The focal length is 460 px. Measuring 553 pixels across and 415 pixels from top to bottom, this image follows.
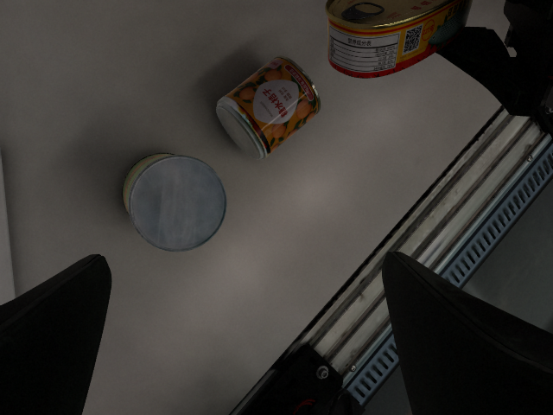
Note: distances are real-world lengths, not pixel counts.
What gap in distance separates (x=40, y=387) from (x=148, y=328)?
364 mm

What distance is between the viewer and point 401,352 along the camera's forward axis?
13.2cm

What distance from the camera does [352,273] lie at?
52.9 centimetres

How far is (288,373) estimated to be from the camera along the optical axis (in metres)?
0.502

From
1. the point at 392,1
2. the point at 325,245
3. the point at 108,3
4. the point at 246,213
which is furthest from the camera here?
the point at 325,245

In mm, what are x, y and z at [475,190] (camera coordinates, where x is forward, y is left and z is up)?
(584, -253, 21)

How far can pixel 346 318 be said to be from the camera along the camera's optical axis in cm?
53.5

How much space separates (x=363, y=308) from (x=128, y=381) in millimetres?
269

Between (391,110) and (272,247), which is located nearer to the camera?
(272,247)

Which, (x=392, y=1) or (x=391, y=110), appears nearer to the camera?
(x=392, y=1)

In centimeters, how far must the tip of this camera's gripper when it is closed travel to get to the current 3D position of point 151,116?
31.8

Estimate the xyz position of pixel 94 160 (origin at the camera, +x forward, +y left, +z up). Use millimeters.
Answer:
(410, 162, 42)

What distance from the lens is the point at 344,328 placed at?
0.535 m

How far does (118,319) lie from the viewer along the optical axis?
1.431ft

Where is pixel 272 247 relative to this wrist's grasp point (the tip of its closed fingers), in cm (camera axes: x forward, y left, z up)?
(34.8, -0.5, -2.9)

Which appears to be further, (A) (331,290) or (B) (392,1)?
(A) (331,290)

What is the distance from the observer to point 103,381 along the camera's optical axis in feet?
1.439

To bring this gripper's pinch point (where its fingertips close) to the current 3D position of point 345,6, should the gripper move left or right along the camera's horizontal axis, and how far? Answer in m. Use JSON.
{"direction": "right", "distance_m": 0.059}

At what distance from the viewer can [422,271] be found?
0.124 m

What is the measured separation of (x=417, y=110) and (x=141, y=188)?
339 millimetres

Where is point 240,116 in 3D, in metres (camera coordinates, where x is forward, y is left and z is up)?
(0.390, 0.030, 0.077)

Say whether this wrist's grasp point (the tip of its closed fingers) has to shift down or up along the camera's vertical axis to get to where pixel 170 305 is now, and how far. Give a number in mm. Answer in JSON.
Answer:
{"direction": "down", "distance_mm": 84}

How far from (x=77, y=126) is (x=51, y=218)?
0.273 feet

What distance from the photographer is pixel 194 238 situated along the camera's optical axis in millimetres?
366

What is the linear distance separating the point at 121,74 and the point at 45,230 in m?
0.152

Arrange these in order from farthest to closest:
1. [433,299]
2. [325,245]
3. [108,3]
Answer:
[325,245] > [108,3] > [433,299]

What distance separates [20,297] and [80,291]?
1.8 cm
